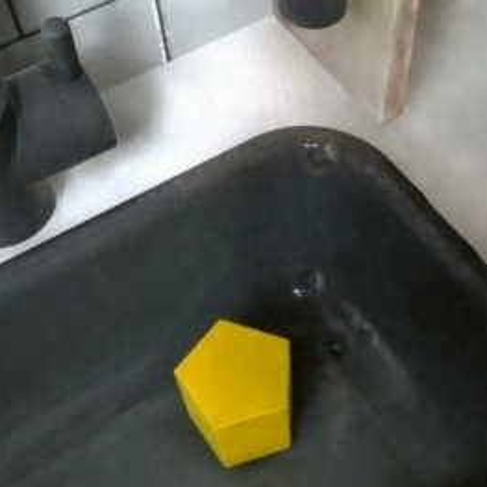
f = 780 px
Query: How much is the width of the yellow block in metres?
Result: approx. 0.038 metres
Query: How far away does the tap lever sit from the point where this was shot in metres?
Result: approx. 0.234 metres
